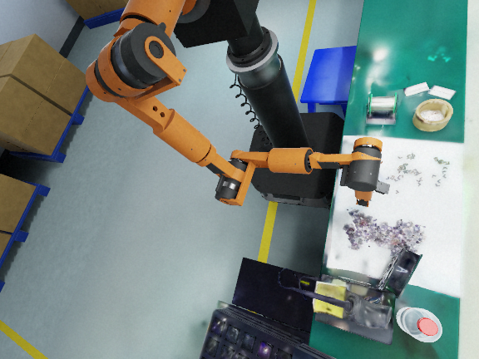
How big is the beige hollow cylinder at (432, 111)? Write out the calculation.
Actual size ≈ 10.0 cm
Endpoints: (432, 99), (432, 131)
Size in the image = 131 - 99 = 32 px
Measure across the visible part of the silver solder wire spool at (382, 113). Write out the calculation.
Actual size ≈ 9.7 cm
Endpoints: (382, 96), (382, 124)
Size in the image = 124 - 96 = 28 px
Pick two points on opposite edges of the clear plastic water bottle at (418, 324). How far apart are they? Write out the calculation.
Actual size ≈ 6.1 cm
Endpoints: (412, 335), (427, 310)
Size in the image = √((427 - 412)² + (335 - 310)²) = 29 px
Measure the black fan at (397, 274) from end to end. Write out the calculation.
Actual size ≈ 11.4 cm
Endpoints: (388, 291), (410, 251)
Size in the image = √((410 - 388)² + (291 - 251)²) = 46 px
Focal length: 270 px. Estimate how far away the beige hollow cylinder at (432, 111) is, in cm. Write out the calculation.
Distance from the camera = focal length × actual size / size in the image = 270 × 10.0 / 32 = 84.4 cm
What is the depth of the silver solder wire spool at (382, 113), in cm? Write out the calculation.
Distance from the camera = focal length × actual size / size in the image = 270 × 9.7 / 28 = 93.5 cm
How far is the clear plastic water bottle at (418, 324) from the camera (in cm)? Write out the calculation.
Distance from the camera = focal length × actual size / size in the image = 270 × 6.1 / 29 = 56.8 cm
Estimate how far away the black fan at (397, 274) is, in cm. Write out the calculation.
Distance from the camera = focal length × actual size / size in the image = 270 × 11.4 / 46 = 66.9 cm
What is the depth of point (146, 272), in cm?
195.6
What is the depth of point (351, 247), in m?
0.819
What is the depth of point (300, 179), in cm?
128.8
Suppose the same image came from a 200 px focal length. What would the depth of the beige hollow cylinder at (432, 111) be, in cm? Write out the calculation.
Distance from the camera = focal length × actual size / size in the image = 200 × 10.0 / 32 = 62.5 cm
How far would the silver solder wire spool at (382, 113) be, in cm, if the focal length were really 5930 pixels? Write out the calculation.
Distance from the camera = focal length × actual size / size in the image = 5930 × 9.7 / 28 = 2054.3 cm
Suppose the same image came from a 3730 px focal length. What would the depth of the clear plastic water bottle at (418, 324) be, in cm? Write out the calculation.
Distance from the camera = focal length × actual size / size in the image = 3730 × 6.1 / 29 = 784.6 cm
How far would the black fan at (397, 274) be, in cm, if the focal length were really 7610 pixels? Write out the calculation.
Distance from the camera = focal length × actual size / size in the image = 7610 × 11.4 / 46 = 1886.0 cm
